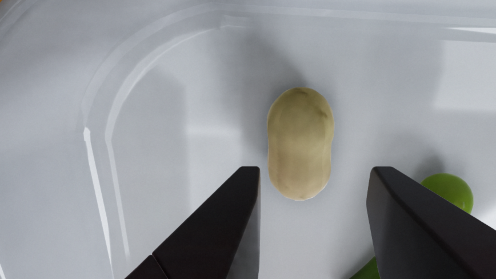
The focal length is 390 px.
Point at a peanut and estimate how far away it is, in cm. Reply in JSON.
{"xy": [298, 115], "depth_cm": 9.0}
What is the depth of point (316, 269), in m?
0.14
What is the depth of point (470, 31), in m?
0.10
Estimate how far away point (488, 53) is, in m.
0.10
